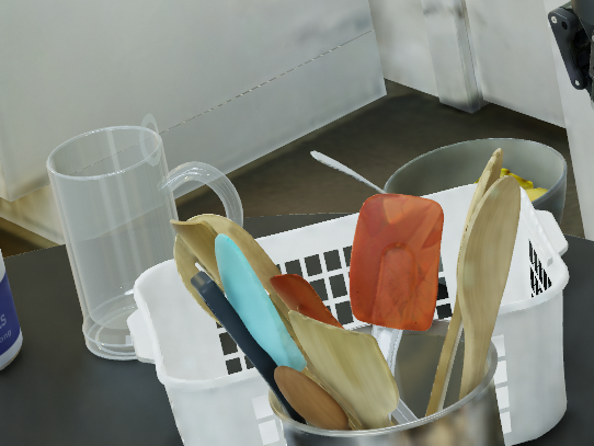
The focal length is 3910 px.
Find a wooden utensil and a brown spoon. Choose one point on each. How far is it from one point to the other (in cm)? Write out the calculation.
Wooden utensil: pixel (501, 201), depth ≈ 241.4 cm
Brown spoon: pixel (318, 414), depth ≈ 238.0 cm
Offset across the image ≈ 17.0 cm
Depth offset = 241.4 - 238.0 = 3.4 cm
Straight-line distance = sqrt(offset across the image^2 + depth offset^2) = sqrt(17.0^2 + 3.4^2) = 17.3 cm
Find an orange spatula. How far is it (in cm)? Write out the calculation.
Position in the image: (387, 238)
Opposite edges: (349, 281), (438, 288)
Size in pixels = sqrt((438 - 349)^2 + (288 - 281)^2) = 89 px
Actual size ≈ 5.7 cm
Distance from the camera = focal length * actual size / size in pixels = 3910 * 5.7 / 89 = 250.4 cm
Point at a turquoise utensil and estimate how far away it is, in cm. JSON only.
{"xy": [254, 306], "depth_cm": 236.3}
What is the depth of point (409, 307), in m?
2.497
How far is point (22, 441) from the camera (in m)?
2.777
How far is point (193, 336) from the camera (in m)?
2.757
